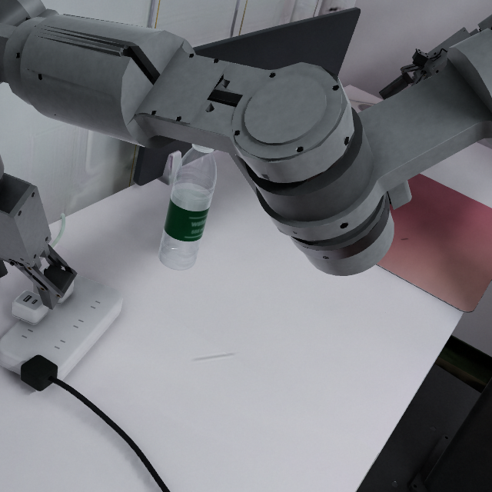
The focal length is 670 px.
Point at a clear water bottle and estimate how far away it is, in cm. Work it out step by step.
Position in the image: (183, 213)
Edge pixels: (168, 204), (208, 214)
Apparent size = √((208 - 168)² + (214 - 204)²) = 41 px
Actual size ≈ 6.0 cm
Distance = focal length × actual size / apparent size = 670 × 6.0 / 41 = 98.0 cm
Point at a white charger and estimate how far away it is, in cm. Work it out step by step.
Position in the image: (24, 303)
Edge pixels: (14, 300), (46, 314)
Apparent size = √((46 - 14)² + (314 - 300)²) = 35 px
Actual size ≈ 4.4 cm
Distance = focal length × actual size / apparent size = 670 × 4.4 / 35 = 84.2 cm
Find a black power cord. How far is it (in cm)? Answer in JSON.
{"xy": [38, 376], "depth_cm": 73.6}
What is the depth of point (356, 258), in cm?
42.8
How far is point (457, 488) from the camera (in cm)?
116.0
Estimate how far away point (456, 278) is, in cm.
121.1
